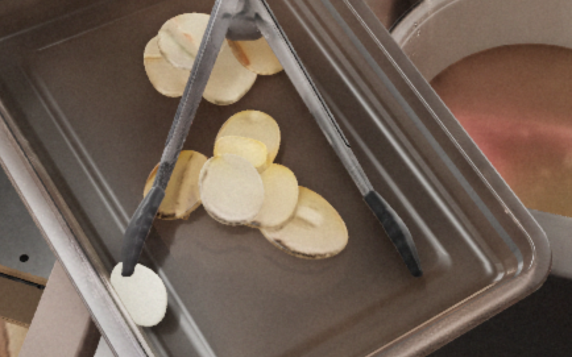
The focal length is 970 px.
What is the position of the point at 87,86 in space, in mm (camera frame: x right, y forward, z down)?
(-122, 631, -56)

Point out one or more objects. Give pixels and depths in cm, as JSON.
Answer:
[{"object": "potato slice", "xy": [240, 179], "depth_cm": 58.9}]

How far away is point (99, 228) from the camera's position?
0.58 metres

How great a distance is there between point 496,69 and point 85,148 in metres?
0.46

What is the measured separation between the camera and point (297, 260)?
57.8 cm

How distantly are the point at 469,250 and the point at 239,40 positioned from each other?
198mm

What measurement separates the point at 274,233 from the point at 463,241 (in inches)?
4.62

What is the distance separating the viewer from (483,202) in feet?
1.92

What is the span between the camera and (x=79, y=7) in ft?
2.18

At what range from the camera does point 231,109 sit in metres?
0.63

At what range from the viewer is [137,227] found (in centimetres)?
54.8

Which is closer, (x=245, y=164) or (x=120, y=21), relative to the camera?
(x=245, y=164)

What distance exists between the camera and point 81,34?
0.65 m

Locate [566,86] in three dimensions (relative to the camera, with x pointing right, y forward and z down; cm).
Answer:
(26.9, 92.0, -8.9)

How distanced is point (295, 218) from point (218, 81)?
10.8cm

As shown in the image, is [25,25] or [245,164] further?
[25,25]

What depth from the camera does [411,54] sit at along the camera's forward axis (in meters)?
0.88
